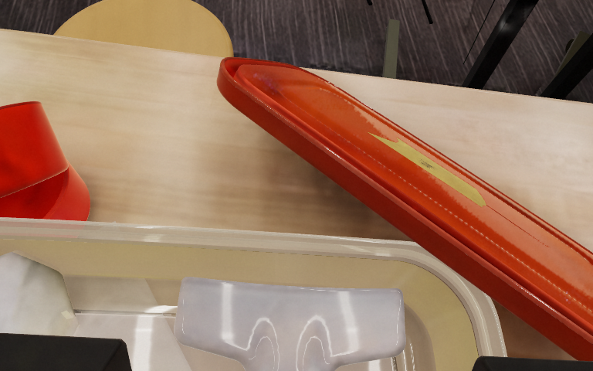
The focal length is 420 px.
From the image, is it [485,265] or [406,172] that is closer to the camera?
[485,265]

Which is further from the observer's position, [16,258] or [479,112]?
[479,112]

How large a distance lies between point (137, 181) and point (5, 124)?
8.9 cm

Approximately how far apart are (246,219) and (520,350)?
0.526 feet

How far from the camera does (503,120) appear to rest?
0.287m

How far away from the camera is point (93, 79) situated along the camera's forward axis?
28.7cm

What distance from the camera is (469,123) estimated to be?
0.284 meters

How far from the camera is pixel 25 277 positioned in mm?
188

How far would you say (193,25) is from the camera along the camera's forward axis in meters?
0.735

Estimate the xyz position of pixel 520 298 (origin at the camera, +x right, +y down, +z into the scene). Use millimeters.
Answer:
(78, 39, 148)

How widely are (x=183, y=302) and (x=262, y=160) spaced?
12.1cm

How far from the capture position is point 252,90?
0.629ft

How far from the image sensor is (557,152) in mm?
277

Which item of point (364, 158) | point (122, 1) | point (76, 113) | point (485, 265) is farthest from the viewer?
point (122, 1)

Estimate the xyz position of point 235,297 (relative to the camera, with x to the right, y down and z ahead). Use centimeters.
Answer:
(-2.3, 4.2, 16.0)

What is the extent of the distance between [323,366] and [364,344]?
0.055ft

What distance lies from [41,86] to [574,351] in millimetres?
322

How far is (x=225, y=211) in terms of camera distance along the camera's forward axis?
0.247 meters

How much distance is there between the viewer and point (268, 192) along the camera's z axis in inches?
10.00

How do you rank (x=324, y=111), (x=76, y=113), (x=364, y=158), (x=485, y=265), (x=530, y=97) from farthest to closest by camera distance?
1. (x=530, y=97)
2. (x=76, y=113)
3. (x=324, y=111)
4. (x=364, y=158)
5. (x=485, y=265)

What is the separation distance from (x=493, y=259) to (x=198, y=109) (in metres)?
0.200

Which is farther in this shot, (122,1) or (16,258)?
(122,1)

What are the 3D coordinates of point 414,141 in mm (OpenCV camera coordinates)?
(69, -26, 249)
